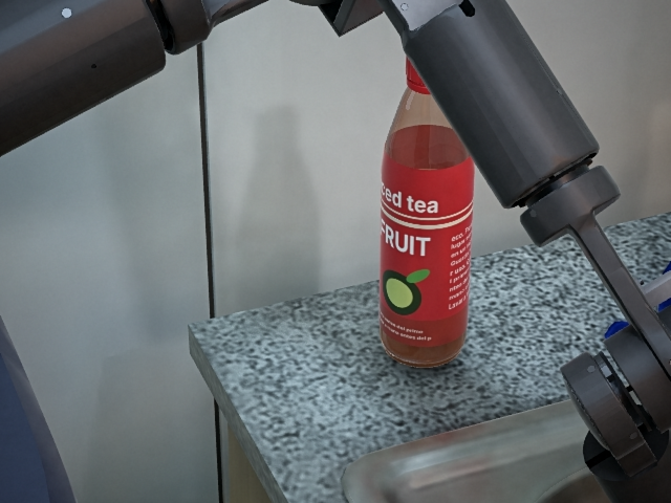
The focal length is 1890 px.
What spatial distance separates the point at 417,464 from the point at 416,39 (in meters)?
0.34

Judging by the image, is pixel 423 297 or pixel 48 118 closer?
pixel 48 118

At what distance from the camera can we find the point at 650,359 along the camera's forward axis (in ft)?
3.10

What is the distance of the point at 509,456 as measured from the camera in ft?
4.00

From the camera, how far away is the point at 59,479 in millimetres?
564

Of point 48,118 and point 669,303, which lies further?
point 669,303

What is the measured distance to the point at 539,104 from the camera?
0.96 meters

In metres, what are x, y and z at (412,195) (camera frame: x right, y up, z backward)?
(0.050, 0.036, -1.216)

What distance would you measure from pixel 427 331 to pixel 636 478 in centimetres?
31.7

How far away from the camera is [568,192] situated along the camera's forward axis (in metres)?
0.96

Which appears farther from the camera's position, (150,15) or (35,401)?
(150,15)

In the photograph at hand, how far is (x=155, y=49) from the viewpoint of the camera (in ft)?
3.31

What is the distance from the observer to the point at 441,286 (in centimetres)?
125.6

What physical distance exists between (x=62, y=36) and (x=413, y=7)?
0.18 meters

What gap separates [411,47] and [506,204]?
9.6cm

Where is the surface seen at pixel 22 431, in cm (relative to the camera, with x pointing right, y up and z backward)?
(-9.5, -5.5, -57.4)

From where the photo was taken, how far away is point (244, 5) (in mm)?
1037
